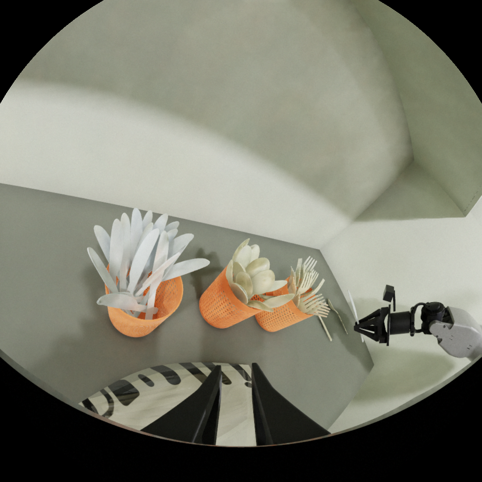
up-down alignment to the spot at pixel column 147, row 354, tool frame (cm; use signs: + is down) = 9.7
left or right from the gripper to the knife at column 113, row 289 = left
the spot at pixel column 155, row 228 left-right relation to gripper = left
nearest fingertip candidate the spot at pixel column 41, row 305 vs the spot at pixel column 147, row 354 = spot at pixel column 147, row 354
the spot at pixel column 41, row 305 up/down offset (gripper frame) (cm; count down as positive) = 1.4
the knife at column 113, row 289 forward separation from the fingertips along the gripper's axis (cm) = 6.7
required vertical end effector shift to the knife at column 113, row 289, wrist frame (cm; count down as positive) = -2.2
